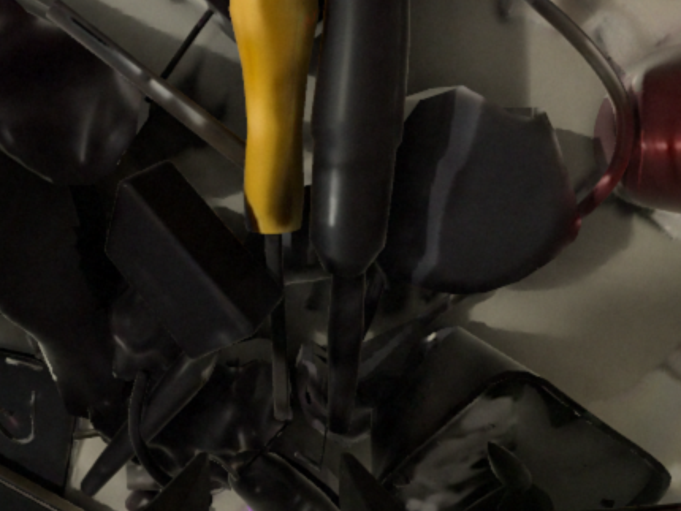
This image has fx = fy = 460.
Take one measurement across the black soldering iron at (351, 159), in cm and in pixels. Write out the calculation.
True size ~ 2.4 cm
Opposite edges: (312, 157), (394, 163)
Size in the image = sqrt((394 - 312)**2 + (163 - 157)**2) = 82 px
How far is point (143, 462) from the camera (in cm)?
17.1
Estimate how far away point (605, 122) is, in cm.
17.0
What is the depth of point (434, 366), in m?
0.165
